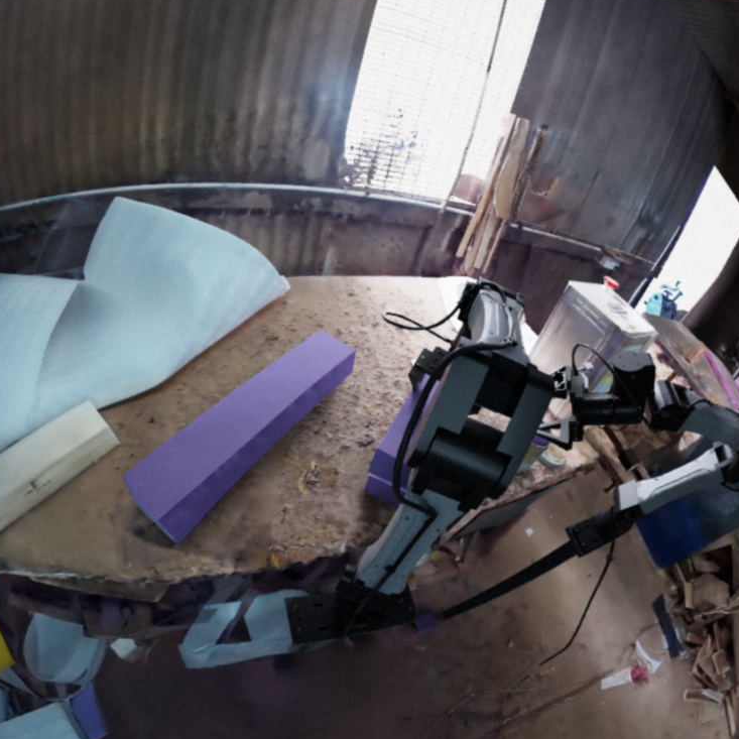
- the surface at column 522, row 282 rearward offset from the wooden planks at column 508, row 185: 81.0 cm
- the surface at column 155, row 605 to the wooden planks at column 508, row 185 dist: 221.7 cm
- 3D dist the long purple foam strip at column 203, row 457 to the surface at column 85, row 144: 131.7 cm
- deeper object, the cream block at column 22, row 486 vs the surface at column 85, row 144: the surface at column 85, row 144
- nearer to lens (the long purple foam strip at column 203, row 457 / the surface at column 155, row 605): the long purple foam strip at column 203, row 457
